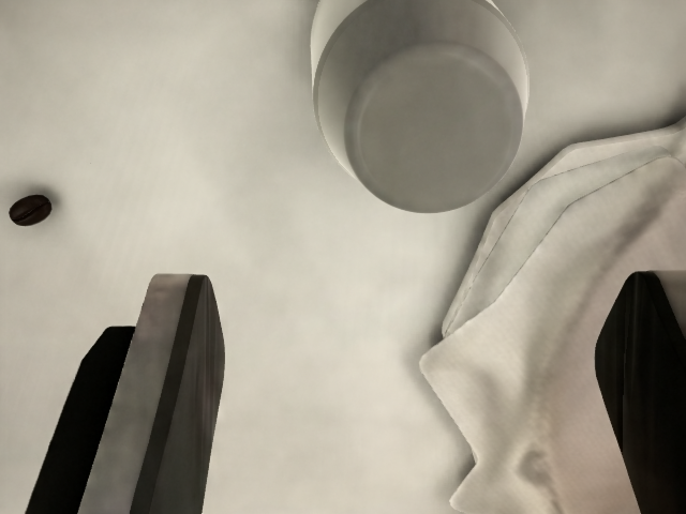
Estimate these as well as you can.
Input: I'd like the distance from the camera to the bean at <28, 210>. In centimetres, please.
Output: 17.7 centimetres.
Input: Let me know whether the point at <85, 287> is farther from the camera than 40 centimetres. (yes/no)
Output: No.
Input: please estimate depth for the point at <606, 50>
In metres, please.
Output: 0.162 metres.
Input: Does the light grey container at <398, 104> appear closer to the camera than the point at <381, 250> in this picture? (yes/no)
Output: Yes.
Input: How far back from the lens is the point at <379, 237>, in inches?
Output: 7.4 inches.
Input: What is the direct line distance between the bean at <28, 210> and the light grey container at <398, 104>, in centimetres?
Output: 12.4 centimetres.
